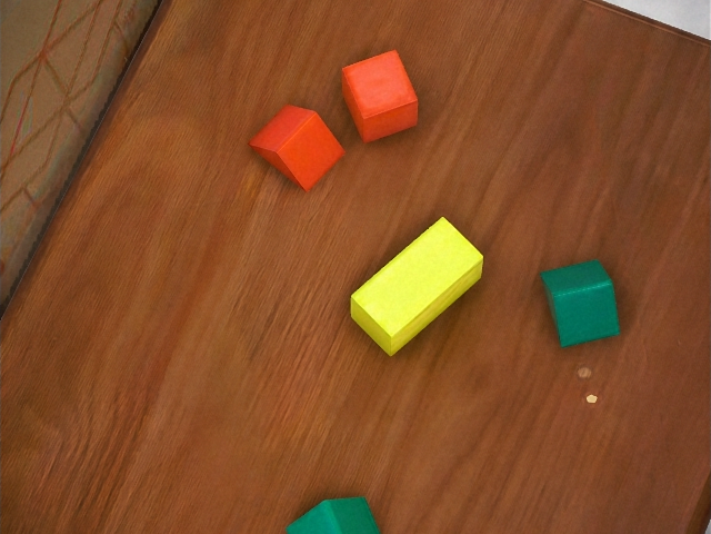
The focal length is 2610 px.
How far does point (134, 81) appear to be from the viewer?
130.2cm

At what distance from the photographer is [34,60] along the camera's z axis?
1253 millimetres

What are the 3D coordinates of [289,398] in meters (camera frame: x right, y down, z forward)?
(-0.031, 0.062, 1.240)

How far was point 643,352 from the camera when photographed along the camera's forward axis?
1.248 m

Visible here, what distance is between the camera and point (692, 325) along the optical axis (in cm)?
125.3

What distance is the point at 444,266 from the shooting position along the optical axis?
1.233m

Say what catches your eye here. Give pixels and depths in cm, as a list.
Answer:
- red triangular block [304, 136]: 127.1 cm
- small green block [583, 314]: 124.3 cm
- red cube [384, 86]: 126.7 cm
- yellow block [403, 315]: 122.4 cm

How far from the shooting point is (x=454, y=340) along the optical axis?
4.102 ft

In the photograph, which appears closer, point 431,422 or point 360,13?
point 431,422

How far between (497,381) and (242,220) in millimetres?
148

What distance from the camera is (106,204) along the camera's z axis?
1.277 metres

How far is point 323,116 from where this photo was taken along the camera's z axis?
50.97 inches

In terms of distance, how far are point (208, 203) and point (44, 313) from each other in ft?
0.316

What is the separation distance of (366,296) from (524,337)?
0.269 ft

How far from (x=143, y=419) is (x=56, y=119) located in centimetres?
16.0

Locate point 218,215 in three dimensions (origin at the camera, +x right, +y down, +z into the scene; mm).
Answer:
(-67, -25, 1275)
